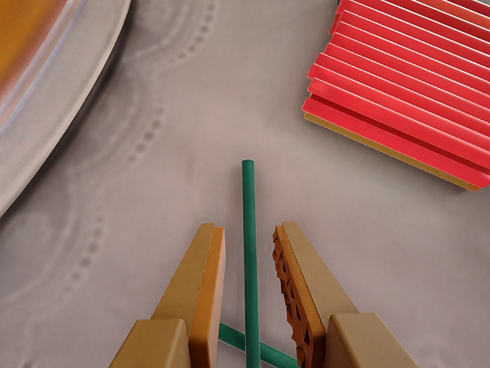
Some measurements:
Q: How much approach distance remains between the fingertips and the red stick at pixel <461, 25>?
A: about 0.035 metres
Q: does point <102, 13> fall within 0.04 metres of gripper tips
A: no
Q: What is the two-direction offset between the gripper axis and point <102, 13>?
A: left 0.050 metres, then up 0.073 metres
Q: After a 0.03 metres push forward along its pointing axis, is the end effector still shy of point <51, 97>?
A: no
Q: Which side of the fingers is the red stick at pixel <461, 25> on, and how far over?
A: right 0.083 metres
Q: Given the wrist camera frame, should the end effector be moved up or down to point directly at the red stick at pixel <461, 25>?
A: up
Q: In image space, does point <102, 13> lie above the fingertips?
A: yes
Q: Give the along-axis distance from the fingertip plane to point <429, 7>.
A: about 0.038 metres
